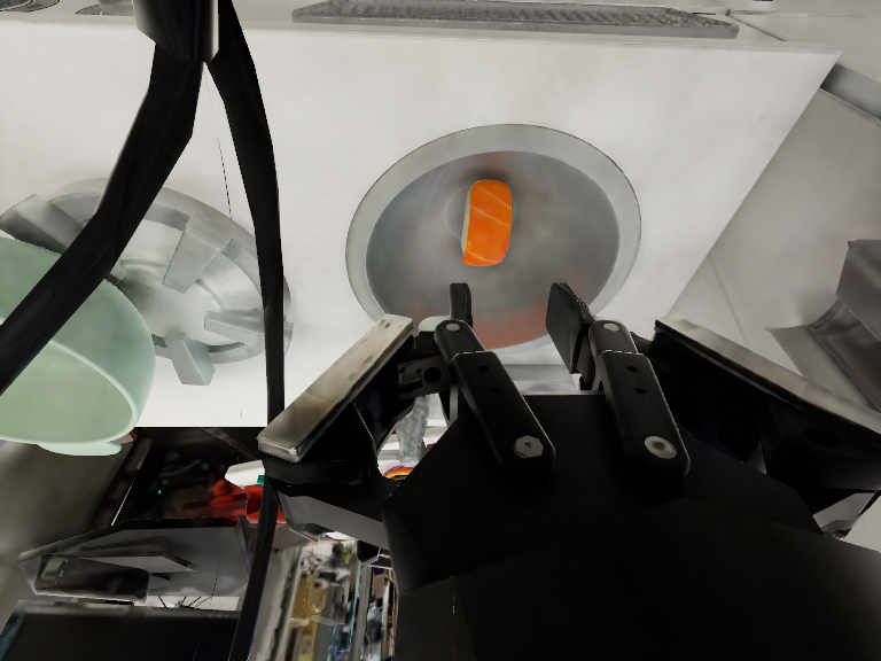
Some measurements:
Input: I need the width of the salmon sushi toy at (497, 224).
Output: 1.2 inches
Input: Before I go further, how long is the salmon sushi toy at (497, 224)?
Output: 2.2 inches
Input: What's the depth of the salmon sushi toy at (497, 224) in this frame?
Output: 9.5 inches
